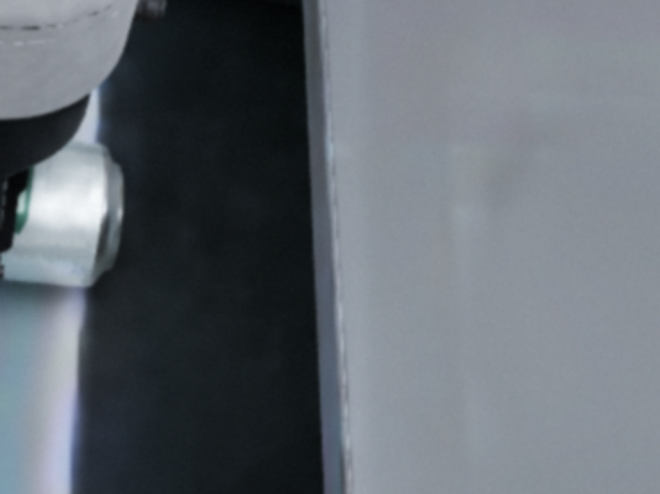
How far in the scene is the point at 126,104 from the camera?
51.6 cm

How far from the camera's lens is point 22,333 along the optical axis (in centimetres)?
44.4

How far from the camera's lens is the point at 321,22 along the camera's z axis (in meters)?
0.289

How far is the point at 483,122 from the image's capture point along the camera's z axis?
0.294 meters

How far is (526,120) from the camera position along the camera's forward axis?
30.0 centimetres

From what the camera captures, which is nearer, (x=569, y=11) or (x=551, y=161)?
(x=551, y=161)

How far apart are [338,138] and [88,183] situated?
17.1 cm

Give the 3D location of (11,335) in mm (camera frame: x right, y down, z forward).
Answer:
(-149, 41, 442)

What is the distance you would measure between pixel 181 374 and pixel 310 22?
8.67 inches

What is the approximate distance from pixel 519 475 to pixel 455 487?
0.062 feet

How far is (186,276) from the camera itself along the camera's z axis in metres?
0.486

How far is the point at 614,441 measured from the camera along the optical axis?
26.1 centimetres

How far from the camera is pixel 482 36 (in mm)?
310

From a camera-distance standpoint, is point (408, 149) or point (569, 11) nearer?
point (408, 149)

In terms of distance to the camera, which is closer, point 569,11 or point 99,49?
point 99,49

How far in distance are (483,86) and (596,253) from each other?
62 millimetres

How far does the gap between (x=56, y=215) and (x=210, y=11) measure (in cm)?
21.3

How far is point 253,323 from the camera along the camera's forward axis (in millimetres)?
488

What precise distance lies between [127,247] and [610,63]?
25.9 cm

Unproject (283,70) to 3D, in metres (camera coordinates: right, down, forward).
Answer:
(-0.028, -0.105, 0.564)

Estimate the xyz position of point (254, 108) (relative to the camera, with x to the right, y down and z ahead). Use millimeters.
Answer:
(-43, -80, 545)
